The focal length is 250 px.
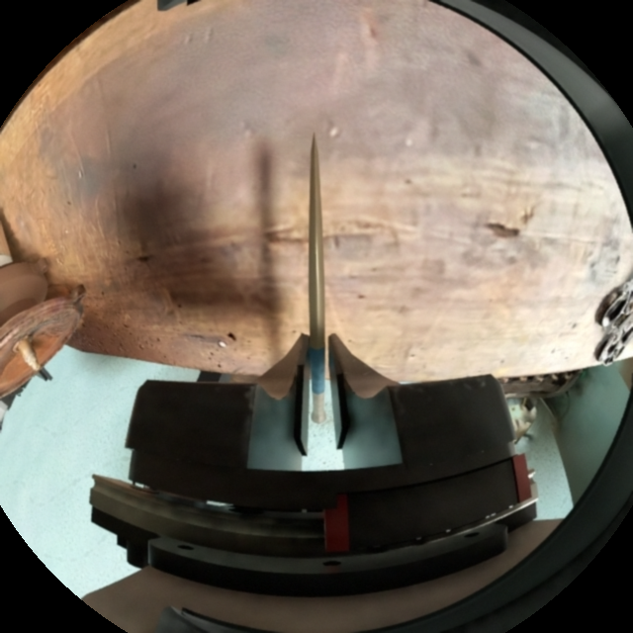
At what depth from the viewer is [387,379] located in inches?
3.03

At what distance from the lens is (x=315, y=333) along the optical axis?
0.135 metres

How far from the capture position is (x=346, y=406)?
0.081 metres

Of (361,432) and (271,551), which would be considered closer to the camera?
(271,551)

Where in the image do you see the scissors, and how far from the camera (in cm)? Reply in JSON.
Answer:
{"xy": [601, 314], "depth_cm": 14.7}

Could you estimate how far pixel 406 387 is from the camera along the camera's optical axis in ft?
0.108

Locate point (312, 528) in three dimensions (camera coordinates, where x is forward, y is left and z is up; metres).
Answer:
(0.027, 0.001, -0.030)

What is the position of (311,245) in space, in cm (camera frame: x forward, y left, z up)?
(10.7, 0.2, 3.0)

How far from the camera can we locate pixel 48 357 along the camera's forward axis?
201mm

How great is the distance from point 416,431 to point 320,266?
0.303ft

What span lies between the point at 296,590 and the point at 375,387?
0.057m

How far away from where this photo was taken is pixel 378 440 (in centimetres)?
4.0

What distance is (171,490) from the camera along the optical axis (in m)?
0.024

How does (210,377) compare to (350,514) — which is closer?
(350,514)

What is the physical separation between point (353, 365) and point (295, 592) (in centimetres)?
8.0

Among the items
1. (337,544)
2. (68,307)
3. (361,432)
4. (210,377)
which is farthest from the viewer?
(210,377)

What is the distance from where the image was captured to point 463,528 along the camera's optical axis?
0.024 meters
